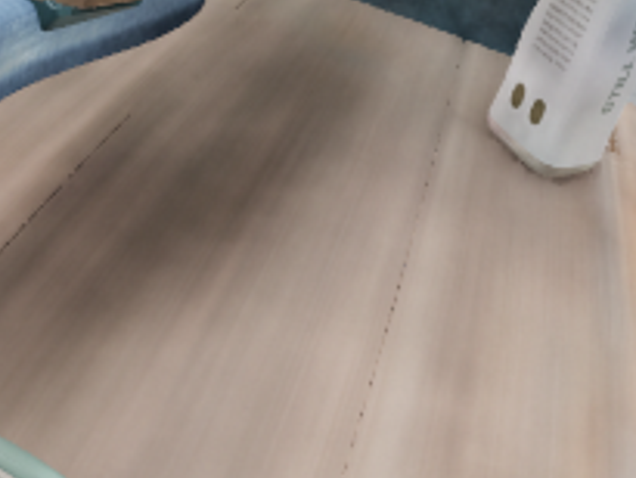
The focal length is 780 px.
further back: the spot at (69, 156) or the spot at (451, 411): The spot at (69, 156)
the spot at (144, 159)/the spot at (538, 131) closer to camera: The spot at (144, 159)
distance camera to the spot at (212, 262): 0.309 m
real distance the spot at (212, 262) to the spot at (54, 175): 0.081 m
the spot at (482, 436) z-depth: 0.274 m
